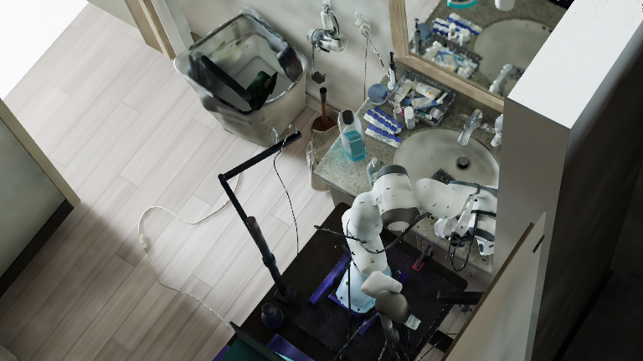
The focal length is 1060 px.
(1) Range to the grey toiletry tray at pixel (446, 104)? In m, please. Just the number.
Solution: 4.14
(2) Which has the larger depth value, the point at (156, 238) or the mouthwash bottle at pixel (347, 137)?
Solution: point at (156, 238)
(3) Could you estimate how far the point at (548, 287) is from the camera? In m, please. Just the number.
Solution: 3.21
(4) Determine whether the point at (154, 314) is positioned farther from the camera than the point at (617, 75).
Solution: Yep.
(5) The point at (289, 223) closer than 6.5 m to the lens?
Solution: Yep.
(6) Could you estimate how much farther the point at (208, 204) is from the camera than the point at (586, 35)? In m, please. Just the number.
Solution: 2.66
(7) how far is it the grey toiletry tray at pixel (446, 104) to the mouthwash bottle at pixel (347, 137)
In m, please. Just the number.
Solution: 0.47
